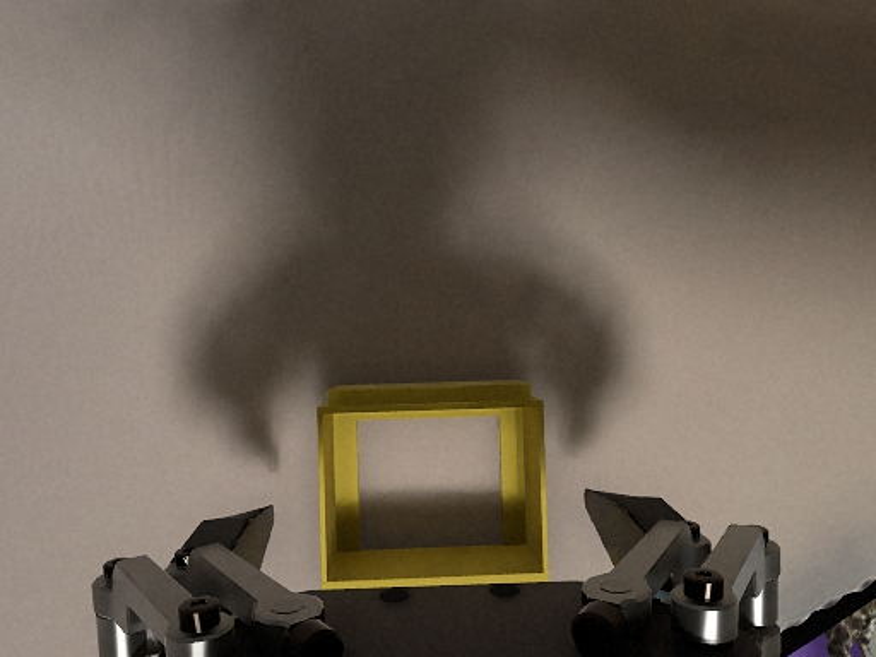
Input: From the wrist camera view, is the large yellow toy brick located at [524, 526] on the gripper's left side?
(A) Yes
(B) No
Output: B
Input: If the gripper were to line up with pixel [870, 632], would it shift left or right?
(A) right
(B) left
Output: A
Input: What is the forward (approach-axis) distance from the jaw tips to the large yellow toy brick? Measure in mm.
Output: 11 millimeters
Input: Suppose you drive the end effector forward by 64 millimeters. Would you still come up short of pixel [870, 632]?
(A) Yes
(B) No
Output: B
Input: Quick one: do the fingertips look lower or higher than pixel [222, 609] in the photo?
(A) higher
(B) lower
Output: A
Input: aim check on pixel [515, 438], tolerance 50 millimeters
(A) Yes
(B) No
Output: A
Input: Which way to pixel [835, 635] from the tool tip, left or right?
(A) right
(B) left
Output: A
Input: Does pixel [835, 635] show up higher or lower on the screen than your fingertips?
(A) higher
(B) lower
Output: B
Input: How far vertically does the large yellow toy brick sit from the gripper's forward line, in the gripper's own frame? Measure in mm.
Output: down by 12 millimeters
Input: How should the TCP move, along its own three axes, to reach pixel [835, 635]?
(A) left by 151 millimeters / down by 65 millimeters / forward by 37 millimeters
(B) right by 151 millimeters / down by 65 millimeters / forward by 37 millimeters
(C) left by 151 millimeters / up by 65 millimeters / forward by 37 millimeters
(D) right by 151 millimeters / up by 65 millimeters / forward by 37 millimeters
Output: B
